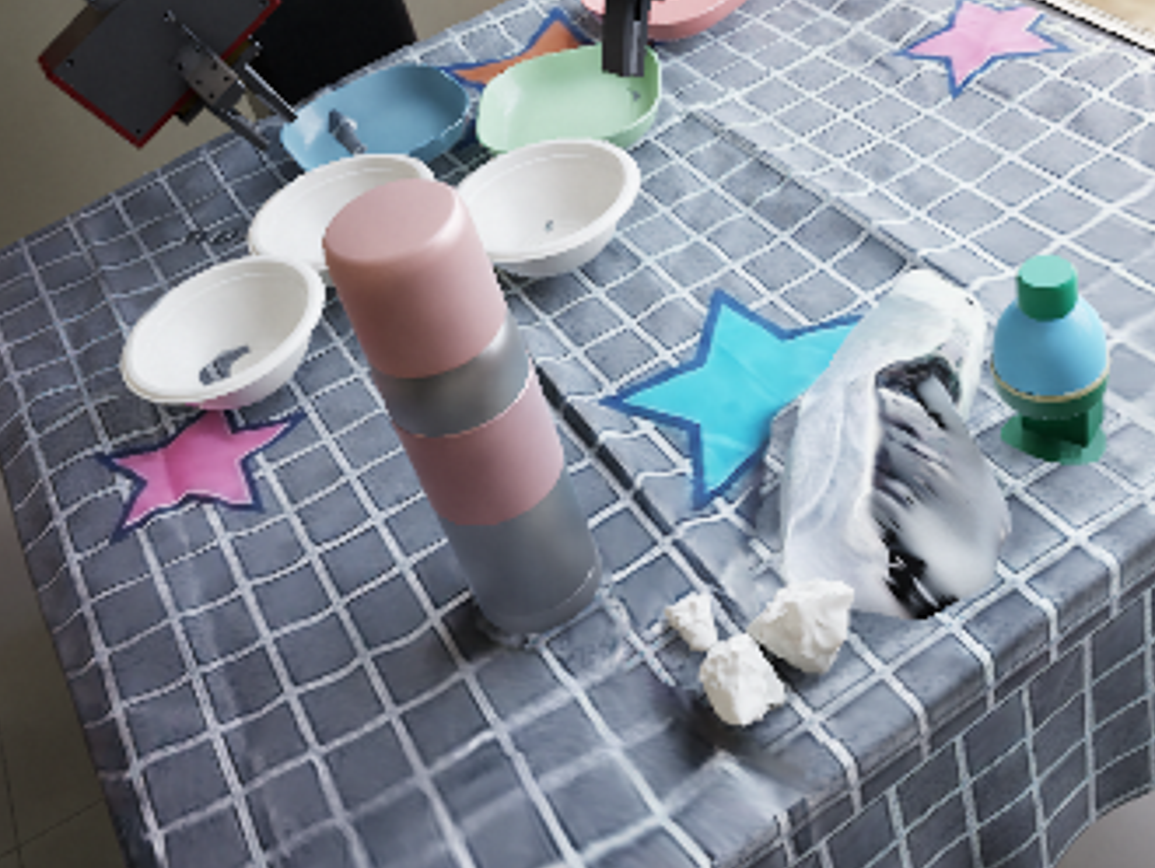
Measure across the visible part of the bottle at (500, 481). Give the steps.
Real size ≈ 6.5 cm
Endpoints: (434, 508), (562, 456)
Apparent size = √((562 − 434)² + (508 − 456)²) = 138 px
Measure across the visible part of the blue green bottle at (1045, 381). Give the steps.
Real size ≈ 5.4 cm
Endpoints: (994, 381), (1109, 381)
Apparent size = 1109 − 994 = 115 px
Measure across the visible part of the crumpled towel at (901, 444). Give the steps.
Real size ≈ 10.0 cm
Endpoints: (791, 444), (976, 444)
Apparent size = 976 − 791 = 185 px
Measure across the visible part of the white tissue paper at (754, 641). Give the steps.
Real size ≈ 7.9 cm
Endpoints: (700, 670), (853, 590)
Apparent size = √((853 − 700)² + (670 − 590)²) = 173 px
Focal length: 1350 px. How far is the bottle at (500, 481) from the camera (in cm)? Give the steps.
Distance from the camera = focal length × real size / apparent size = 1350 × 6.5 / 138 = 63.6 cm
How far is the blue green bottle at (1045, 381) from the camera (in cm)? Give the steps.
Distance from the camera = focal length × real size / apparent size = 1350 × 5.4 / 115 = 63.4 cm
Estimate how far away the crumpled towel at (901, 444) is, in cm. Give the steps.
Distance from the camera = focal length × real size / apparent size = 1350 × 10.0 / 185 = 73.0 cm
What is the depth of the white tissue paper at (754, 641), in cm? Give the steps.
Distance from the camera = focal length × real size / apparent size = 1350 × 7.9 / 173 = 61.6 cm
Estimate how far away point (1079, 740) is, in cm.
69.9
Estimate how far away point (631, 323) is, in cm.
86.2
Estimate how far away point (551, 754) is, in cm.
62.9
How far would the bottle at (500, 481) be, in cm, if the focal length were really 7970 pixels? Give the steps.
Distance from the camera = focal length × real size / apparent size = 7970 × 6.5 / 138 = 375.4 cm
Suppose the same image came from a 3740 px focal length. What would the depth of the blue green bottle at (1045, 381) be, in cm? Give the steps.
Distance from the camera = focal length × real size / apparent size = 3740 × 5.4 / 115 = 175.6 cm
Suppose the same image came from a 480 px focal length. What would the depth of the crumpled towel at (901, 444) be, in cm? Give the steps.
Distance from the camera = focal length × real size / apparent size = 480 × 10.0 / 185 = 25.9 cm
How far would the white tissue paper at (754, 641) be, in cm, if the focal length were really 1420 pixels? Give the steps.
Distance from the camera = focal length × real size / apparent size = 1420 × 7.9 / 173 = 64.8 cm
